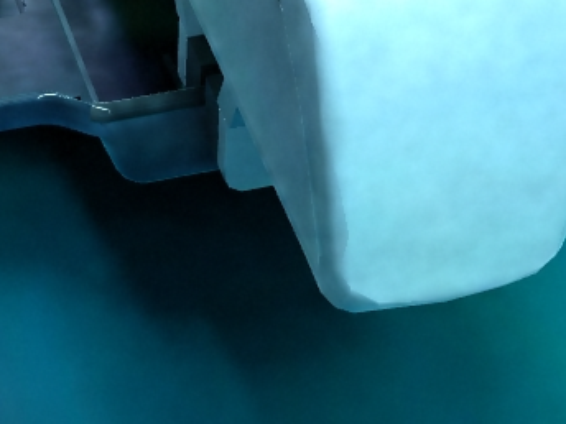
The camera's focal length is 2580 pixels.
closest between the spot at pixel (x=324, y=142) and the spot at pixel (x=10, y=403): spot at pixel (x=324, y=142)
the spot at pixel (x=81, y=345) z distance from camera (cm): 49.3
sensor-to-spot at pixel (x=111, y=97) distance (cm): 50.8
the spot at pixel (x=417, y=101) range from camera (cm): 36.7
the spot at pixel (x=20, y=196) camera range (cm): 52.2
